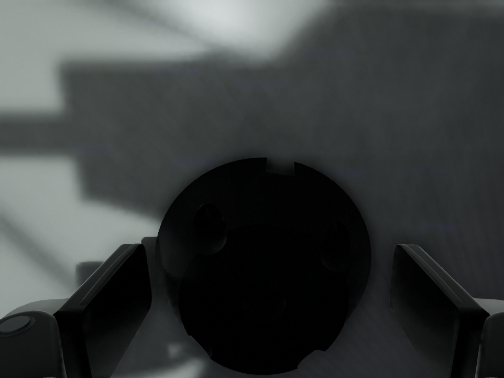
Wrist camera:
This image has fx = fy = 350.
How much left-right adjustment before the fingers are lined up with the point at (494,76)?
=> Right: 6.7 cm
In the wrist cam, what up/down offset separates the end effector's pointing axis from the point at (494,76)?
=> Up: 5.8 cm
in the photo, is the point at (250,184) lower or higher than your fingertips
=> Higher
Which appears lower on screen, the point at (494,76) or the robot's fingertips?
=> The robot's fingertips
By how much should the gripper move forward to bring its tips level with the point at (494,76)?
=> 0.5 cm
